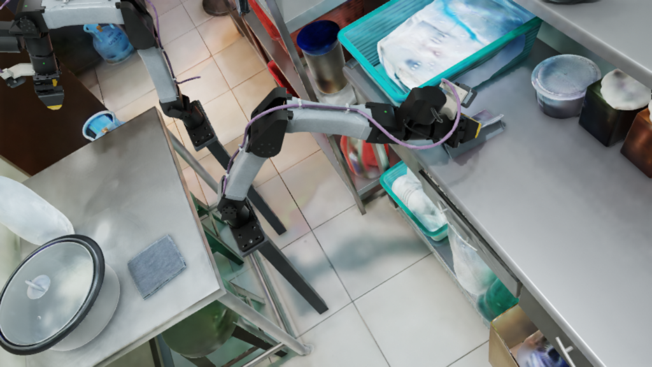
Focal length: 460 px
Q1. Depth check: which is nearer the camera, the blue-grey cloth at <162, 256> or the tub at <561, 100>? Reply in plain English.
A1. The closer one is the tub.

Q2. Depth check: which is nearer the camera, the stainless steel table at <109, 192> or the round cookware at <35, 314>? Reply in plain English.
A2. The closer one is the round cookware.

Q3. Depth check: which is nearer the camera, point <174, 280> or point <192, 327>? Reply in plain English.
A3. The closer one is point <174, 280>.

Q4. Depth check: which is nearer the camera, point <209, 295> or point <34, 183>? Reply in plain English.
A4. The closer one is point <209, 295>.

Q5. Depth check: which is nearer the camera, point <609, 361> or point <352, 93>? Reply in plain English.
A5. The closer one is point <609, 361>.

